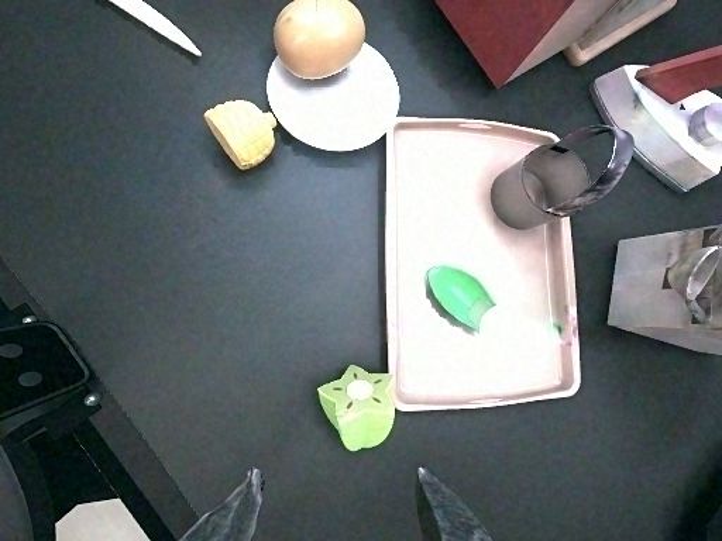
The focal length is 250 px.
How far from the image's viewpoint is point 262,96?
0.621 feet

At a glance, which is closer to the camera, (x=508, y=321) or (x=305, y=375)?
(x=305, y=375)

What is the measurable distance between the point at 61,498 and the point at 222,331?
15.59 inches

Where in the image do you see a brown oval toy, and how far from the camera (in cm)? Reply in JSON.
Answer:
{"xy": [306, 30], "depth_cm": 15.4}

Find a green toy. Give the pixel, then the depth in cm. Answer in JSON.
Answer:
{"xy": [363, 423], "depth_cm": 13.9}

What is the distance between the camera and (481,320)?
0.634 feet

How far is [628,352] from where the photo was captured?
0.694ft

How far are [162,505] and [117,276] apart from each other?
147mm

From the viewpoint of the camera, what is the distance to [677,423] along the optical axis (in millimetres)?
211

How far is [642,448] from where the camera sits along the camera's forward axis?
0.20 m

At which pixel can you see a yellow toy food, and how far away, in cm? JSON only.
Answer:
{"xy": [250, 131], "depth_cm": 15.2}

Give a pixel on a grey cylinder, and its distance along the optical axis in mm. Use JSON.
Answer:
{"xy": [566, 172], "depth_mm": 191}

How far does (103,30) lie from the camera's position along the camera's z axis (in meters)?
0.18

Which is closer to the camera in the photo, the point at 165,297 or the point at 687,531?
the point at 165,297

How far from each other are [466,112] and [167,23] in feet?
0.77

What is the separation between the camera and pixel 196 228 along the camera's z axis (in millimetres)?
172

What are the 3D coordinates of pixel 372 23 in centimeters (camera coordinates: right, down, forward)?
(1.0, -20.8, 21.0)

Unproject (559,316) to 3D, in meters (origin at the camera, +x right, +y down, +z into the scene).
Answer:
(0.158, 0.037, 0.199)

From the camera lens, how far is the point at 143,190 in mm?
170

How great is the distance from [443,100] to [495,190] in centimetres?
9.0
